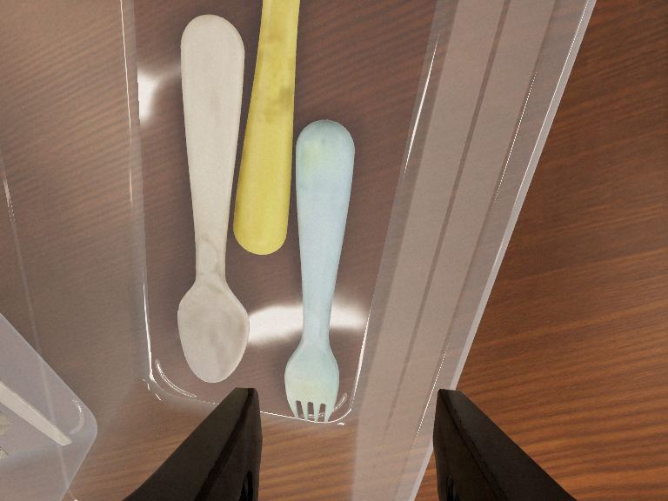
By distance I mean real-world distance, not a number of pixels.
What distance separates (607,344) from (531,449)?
75 mm

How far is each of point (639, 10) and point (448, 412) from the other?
0.154 m

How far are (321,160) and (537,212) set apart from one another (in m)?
0.089

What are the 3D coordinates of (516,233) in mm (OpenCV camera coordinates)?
(74, -7, 206)

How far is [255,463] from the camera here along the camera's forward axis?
8.7cm

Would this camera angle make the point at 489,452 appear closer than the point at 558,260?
Yes

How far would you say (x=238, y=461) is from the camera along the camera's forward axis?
7.4cm

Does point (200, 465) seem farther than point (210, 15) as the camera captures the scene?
No

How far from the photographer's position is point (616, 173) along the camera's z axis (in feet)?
0.625

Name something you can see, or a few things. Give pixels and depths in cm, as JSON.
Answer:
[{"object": "light blue fork", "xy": [326, 230], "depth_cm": 20.2}, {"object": "white spoon", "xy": [222, 60], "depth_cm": 17.3}, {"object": "yellow spoon", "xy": [275, 156], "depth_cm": 19.0}]

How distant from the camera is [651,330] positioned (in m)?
0.223

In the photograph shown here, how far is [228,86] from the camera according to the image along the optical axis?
0.177 metres

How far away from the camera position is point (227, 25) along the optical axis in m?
0.169

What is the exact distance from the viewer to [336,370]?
236 millimetres

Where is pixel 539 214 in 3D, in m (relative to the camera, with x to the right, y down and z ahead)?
(0.082, -0.014, 0.201)

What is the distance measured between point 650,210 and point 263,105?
15.3 cm

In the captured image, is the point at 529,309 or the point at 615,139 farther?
the point at 529,309

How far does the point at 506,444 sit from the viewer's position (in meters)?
0.072
